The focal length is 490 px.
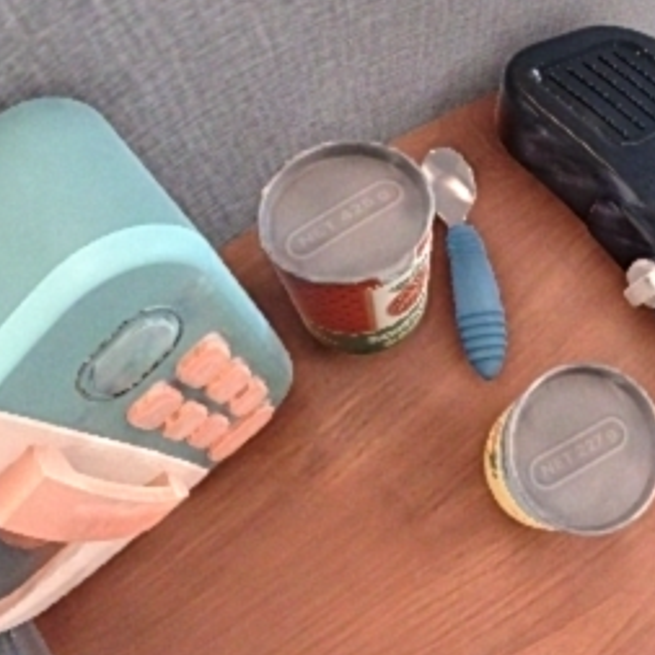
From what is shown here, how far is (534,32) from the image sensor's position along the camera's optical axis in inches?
10.62

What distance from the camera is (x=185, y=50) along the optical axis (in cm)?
17.3

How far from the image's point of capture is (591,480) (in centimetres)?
15.7

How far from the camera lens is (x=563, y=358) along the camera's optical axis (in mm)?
224

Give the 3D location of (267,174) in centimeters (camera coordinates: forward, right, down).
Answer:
(26.4, -3.4, -8.5)

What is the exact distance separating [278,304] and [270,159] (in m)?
0.079

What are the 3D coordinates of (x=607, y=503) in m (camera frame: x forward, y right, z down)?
(0.153, 0.105, 0.063)

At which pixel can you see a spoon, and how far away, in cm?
(477, 280), 22.7 cm

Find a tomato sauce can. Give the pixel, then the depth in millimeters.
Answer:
(330, 236), 181 millimeters

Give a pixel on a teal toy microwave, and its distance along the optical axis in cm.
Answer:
(50,436), 12.0 cm

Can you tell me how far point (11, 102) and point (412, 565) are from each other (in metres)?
0.253

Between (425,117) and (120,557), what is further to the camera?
(425,117)

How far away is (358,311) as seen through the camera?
0.189 meters

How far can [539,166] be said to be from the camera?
253mm

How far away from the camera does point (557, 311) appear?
0.233m

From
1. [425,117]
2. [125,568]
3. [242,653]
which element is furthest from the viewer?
[425,117]

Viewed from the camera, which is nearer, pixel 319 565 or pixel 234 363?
pixel 234 363

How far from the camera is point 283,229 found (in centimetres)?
18.6

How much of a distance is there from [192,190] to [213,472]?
14.2cm

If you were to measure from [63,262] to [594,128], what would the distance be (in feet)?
0.815
